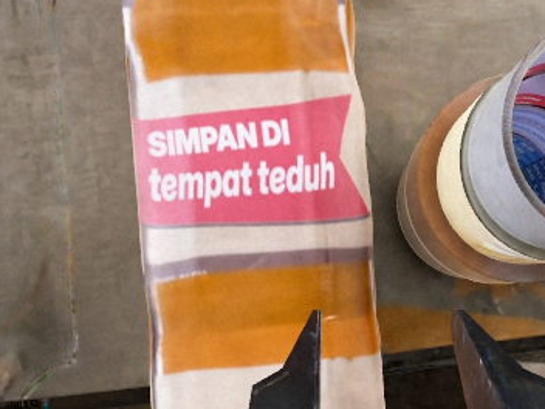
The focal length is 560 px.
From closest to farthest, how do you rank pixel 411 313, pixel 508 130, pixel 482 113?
pixel 508 130 < pixel 482 113 < pixel 411 313

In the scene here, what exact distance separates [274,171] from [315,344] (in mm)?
163

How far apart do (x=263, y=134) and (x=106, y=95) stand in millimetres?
173

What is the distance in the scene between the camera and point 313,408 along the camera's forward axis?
0.092 metres

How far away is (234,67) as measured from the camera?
276mm

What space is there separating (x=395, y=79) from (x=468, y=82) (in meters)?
0.049

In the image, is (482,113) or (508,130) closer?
(508,130)

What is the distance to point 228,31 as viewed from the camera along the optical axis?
27.8 centimetres

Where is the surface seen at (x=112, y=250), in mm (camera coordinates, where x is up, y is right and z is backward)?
(-31, -106, -386)

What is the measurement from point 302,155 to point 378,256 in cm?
12.7

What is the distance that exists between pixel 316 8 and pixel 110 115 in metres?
0.175

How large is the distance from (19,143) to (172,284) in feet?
0.658

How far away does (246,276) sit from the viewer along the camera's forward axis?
0.264m

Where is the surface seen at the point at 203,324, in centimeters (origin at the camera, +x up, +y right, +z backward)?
(-5.6, -3.2, -26.1)

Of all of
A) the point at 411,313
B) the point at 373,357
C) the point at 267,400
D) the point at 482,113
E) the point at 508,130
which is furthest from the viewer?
the point at 411,313

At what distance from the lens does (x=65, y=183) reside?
0.395 metres

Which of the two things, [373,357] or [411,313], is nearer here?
[373,357]

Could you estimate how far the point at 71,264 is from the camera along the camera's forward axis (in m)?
0.387

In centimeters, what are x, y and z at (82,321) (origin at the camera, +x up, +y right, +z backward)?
(-7.9, -12.5, -38.1)

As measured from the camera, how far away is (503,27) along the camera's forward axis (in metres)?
0.380

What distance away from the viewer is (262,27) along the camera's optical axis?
0.908 ft

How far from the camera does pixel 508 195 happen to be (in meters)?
0.198
